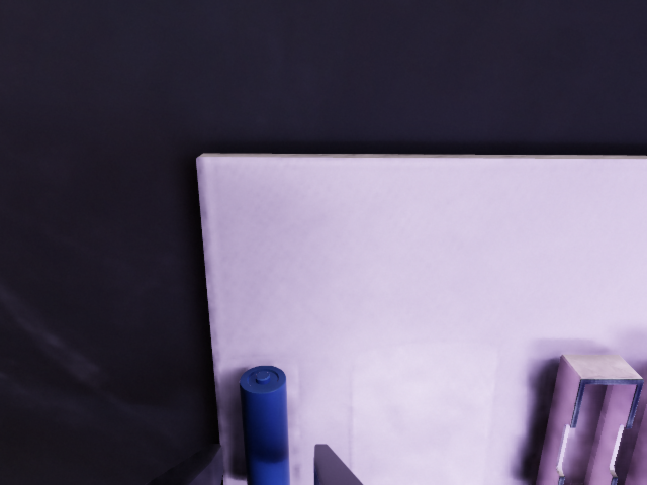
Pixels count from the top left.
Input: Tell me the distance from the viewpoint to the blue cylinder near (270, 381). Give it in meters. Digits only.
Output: 0.151
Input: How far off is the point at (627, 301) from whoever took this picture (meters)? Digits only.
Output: 0.150
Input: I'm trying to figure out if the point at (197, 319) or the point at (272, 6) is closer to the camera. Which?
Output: point at (272, 6)
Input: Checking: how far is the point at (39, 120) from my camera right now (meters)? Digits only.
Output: 0.139
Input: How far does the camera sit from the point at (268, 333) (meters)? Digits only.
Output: 0.155
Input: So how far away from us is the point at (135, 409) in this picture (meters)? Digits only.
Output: 0.173
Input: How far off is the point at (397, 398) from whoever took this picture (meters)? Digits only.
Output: 0.163
